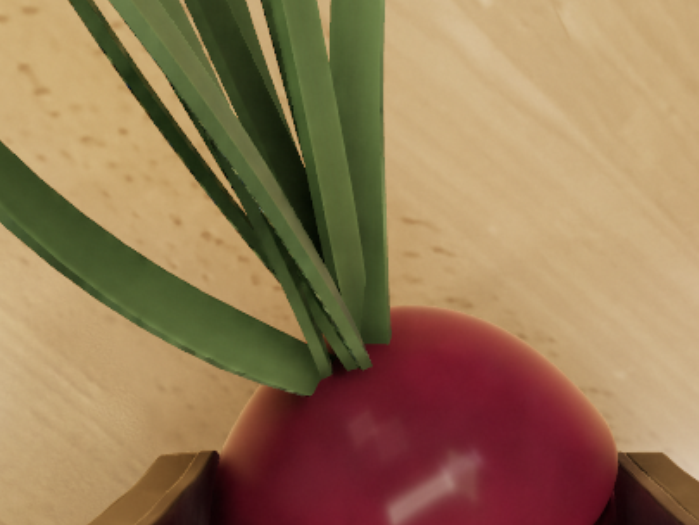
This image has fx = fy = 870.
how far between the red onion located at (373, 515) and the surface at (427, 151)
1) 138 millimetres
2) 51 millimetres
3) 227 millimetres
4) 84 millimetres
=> 1
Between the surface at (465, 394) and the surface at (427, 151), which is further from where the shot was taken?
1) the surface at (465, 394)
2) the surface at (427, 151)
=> 2
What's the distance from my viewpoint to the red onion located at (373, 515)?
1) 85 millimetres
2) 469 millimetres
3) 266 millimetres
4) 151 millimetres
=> 1
